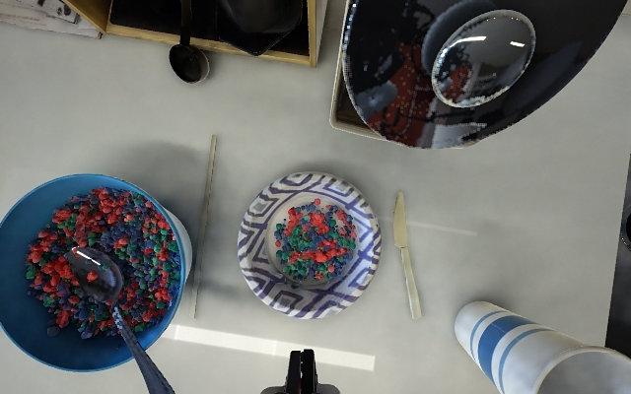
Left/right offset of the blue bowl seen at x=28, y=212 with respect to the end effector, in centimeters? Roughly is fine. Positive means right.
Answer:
-26
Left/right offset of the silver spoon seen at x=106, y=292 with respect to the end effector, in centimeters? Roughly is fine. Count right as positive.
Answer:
-20
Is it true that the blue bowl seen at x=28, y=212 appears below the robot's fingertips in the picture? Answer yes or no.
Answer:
No.
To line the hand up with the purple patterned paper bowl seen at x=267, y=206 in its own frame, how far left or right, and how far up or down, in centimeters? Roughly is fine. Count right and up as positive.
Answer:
(-4, 10)
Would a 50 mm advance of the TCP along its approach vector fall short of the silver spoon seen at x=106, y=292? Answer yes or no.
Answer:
Yes.
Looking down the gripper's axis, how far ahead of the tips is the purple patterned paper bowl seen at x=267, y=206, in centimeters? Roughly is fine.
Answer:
10
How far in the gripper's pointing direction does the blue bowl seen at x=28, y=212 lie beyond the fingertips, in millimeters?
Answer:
69
